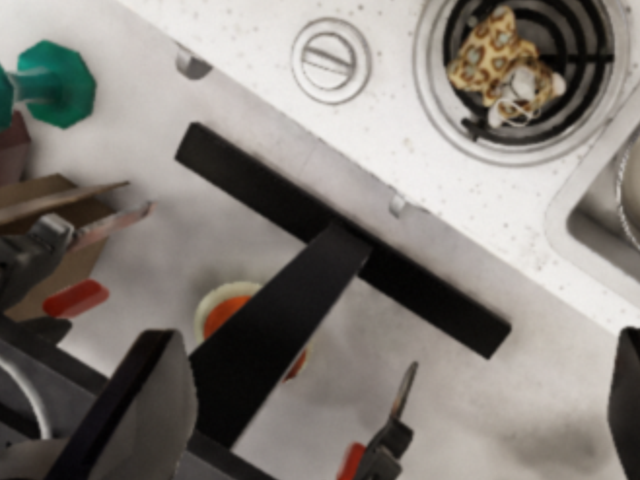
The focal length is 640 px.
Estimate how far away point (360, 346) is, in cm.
112.3
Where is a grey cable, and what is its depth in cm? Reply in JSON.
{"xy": [0, 360], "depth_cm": 32.8}
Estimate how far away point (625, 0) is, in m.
0.38
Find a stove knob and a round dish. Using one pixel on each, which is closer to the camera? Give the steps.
Stove knob: pixel (325, 61), depth ≈ 39.7 cm
Round dish: pixel (205, 306), depth ≈ 107.9 cm
Comparison: 39.7 < 107.9
Closer: stove knob
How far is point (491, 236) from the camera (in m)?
0.44
